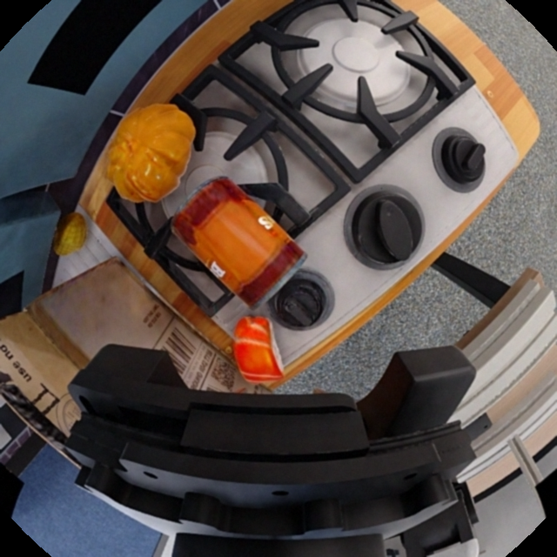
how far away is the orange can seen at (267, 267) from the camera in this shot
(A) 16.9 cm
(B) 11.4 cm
(B)
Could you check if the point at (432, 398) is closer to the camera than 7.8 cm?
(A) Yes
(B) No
(A)
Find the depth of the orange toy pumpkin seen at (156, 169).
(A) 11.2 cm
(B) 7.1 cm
(A)
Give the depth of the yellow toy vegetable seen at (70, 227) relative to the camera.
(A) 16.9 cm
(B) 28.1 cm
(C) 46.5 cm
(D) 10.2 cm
(A)
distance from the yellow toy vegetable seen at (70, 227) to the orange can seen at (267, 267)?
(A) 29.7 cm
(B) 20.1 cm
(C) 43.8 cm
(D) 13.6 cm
(B)
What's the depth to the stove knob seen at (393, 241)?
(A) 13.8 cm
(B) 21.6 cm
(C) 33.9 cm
(A)
